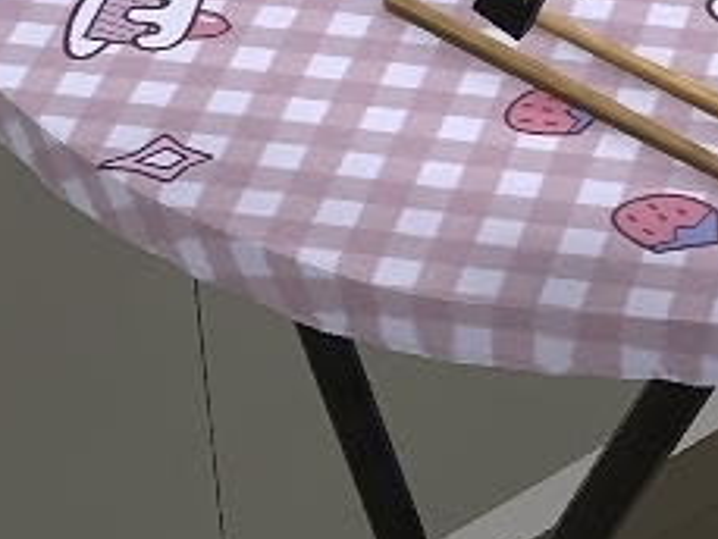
Pixel (644, 471) has a depth from the camera of 112.1 cm.
Pixel (669, 399) appears at a camera distance of 108.3 cm.
Of the two, pixel (396, 509) and pixel (663, 142), the farther is pixel (396, 509).
Pixel (315, 355) sits 131.2 cm from the camera.
Going straight from pixel (315, 355) to pixel (340, 368) covers 1.1 cm.
Pixel (340, 368) sits 131.1 cm from the camera.
